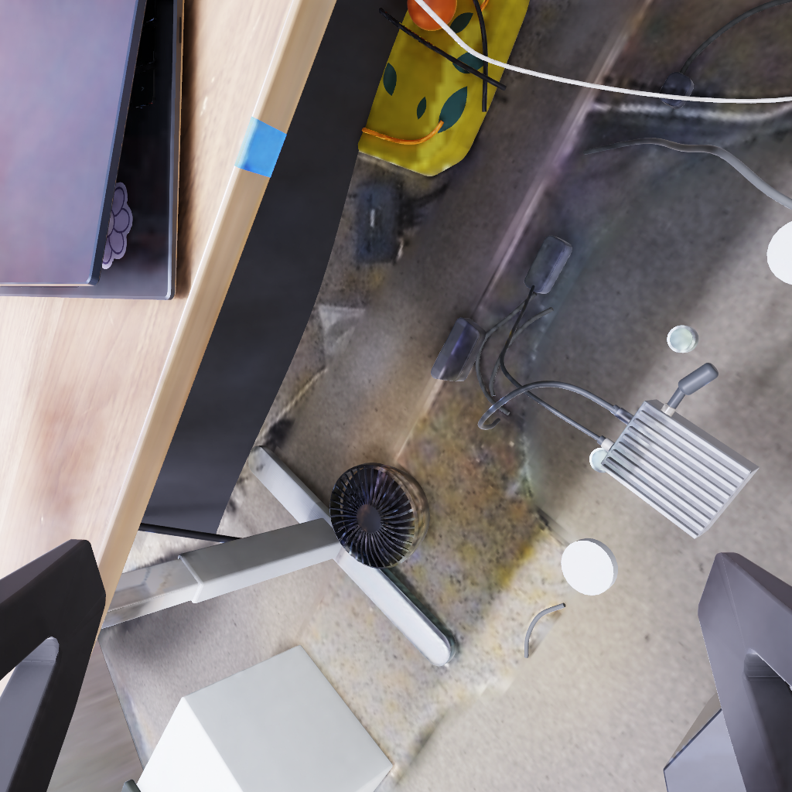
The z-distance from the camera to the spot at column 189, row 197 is 31.0 cm.
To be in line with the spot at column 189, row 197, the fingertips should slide 10.1 cm left.
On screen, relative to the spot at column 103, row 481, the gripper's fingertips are lower.
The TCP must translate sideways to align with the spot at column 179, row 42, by 10.2 cm left.
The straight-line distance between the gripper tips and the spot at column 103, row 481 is 30.9 cm.
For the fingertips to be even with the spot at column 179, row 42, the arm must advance 25.5 cm.
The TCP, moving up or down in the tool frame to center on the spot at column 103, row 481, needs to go 15.1 cm down.
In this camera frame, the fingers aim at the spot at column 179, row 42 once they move up.
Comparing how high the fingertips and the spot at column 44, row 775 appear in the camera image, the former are higher.
